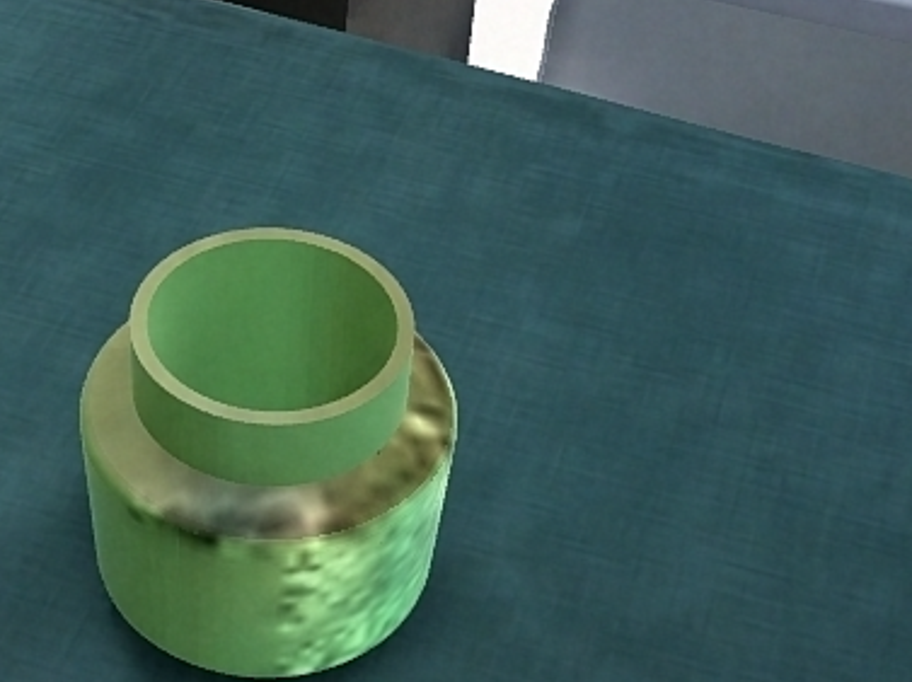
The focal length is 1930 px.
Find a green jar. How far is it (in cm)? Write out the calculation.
Location: (250, 368)
Edges: (268, 227), (268, 677)
Size in the image = 677 - 227 = 450 px
Actual size ≈ 7.0 cm
Depth = focal length · actual size / size in the image = 1930 · 7.0 / 450 = 30.0 cm
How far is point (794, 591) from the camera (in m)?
0.324
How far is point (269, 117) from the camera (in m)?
0.404
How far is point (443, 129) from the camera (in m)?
0.404
